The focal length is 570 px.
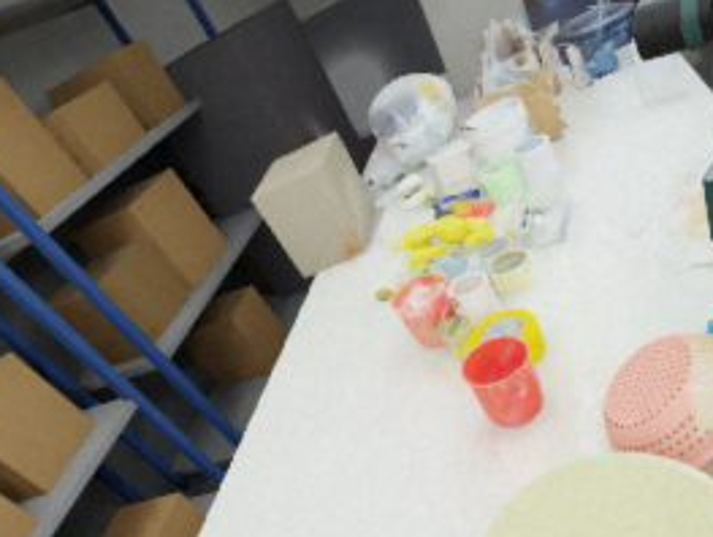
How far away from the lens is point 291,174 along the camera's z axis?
176.2cm

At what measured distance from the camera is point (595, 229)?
1261 mm

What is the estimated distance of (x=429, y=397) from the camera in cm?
106.2

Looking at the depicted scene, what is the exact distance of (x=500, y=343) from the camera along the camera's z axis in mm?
920

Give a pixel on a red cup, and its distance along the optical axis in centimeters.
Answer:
(519,381), 83.2 centimeters

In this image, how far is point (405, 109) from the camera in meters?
2.107

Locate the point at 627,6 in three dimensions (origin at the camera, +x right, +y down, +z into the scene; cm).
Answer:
(105.4, -94.0, 222.3)

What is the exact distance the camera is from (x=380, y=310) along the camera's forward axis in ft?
4.749

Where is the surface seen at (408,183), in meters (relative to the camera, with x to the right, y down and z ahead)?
(0.206, -0.249, 1.945)

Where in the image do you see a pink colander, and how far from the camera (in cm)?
(681,386), 61.5 cm

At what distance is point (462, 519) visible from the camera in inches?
30.72

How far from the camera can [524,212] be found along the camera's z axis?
4.734ft
